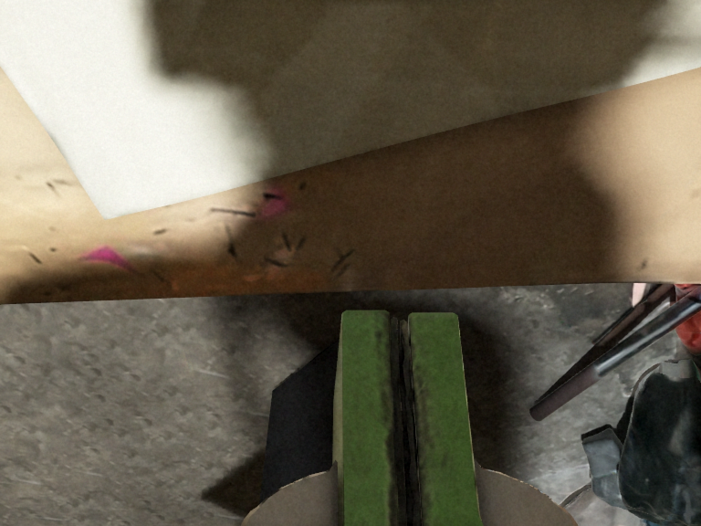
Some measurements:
### Which one is more in the foreground, point x=388, y=18 or the long thin rod at x=612, y=356? Format: JSON
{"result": "point x=388, y=18"}

### What's the z-distance of point x=272, y=498 from the camera, in cm? Format: JSON
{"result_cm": 9.0}

### Depth estimate for point x=672, y=322, please. I need it in cm. Format: JSON
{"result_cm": 85.5}

### dist the long thin rod at x=612, y=356 to point x=272, y=498, in cm? Format: JSON
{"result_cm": 90.7}

